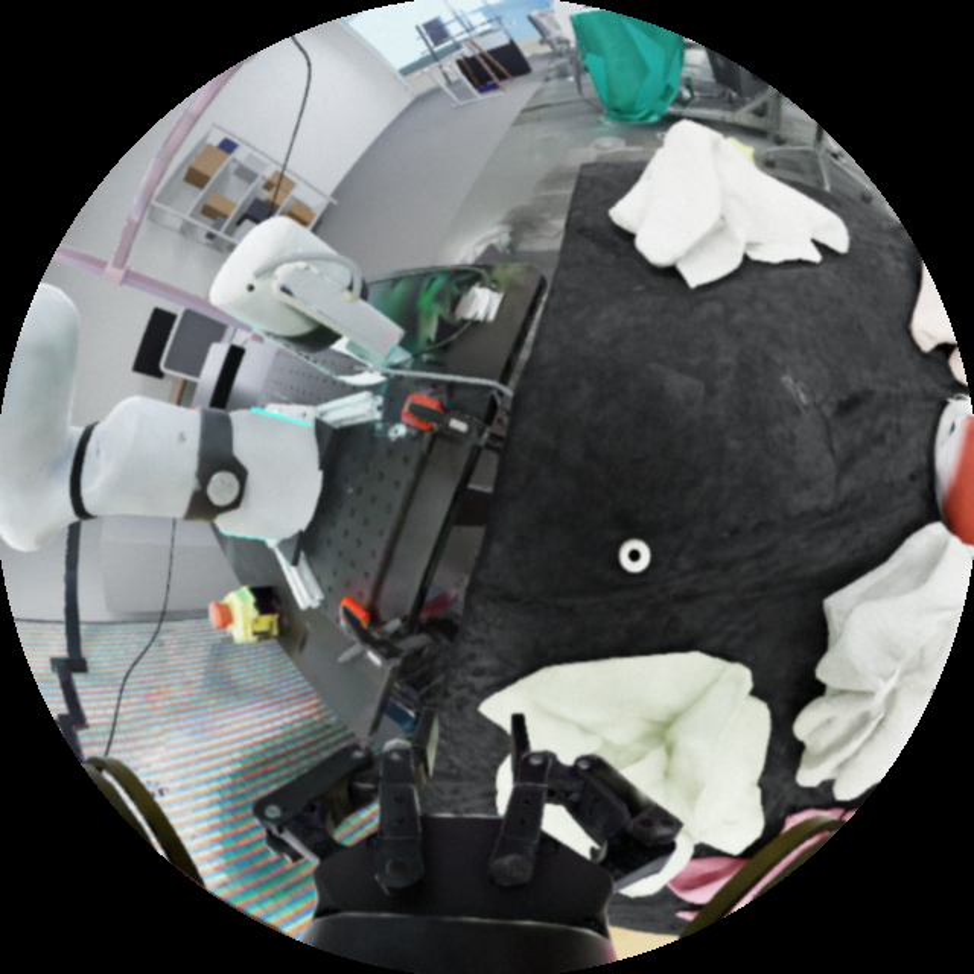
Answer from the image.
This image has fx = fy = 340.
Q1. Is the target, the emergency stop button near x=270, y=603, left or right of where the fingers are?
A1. My answer: left.

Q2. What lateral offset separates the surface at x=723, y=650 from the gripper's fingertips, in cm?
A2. 16.0 cm right to line up with the surface at x=723, y=650.

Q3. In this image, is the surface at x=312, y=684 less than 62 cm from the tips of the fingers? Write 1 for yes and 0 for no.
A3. 1

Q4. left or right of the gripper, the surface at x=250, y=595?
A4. Easy: left.

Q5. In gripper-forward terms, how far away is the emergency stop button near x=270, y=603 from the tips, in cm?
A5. It's 25.8 cm.

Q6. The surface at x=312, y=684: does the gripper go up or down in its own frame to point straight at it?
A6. To aim directly at the surface at x=312, y=684, the end effector must shift, in its own frame, down.

